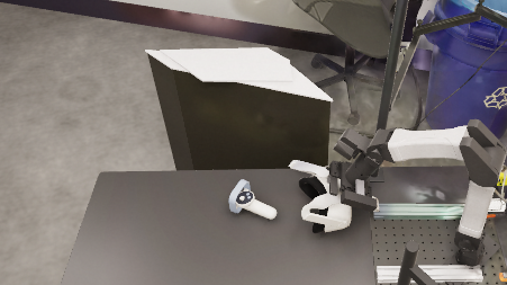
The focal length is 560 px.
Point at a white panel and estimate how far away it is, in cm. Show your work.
Pixel: (226, 62)
Endpoints: (178, 64), (290, 64)
Apparent span = 290 - 178 = 112 px
True span ≈ 41.9 cm
Distance = focal length × true span / apparent span = 560 × 41.9 / 112 = 209.5 cm
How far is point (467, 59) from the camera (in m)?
2.50
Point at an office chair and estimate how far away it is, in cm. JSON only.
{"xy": [373, 28], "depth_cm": 278.8}
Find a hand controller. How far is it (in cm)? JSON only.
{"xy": [265, 211], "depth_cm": 158.1}
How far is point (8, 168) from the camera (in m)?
2.71
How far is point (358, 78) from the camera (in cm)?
309.5
